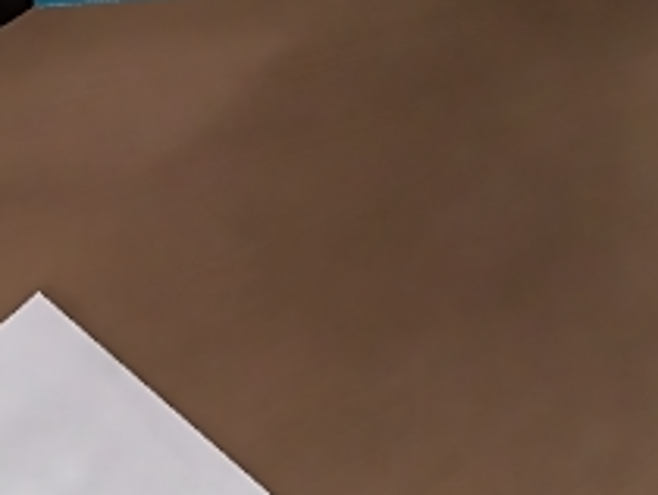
Input: distance the surface at (x=443, y=242) and the surface at (x=371, y=139)
Round it. Write numbers in words.
Output: Six centimetres.
Input: For this image, determine the depth of the surface at (x=452, y=139). Round it. Write numbers in words.
Output: One hundred forty-four centimetres.
Input: Estimate, in the real 3D scene, the distance from the surface at (x=430, y=343) to the surface at (x=86, y=23). Round it. Write numbers in words.
Output: Twenty-one centimetres.
Input: Give the 3D distance separating the surface at (x=79, y=292) and the surface at (x=537, y=462). Round it. Write numbers in words.
Output: Twenty centimetres.
Input: depth from camera for the surface at (x=86, y=23)
Round it. Write numbers in words.
Output: One hundred forty-seven centimetres.
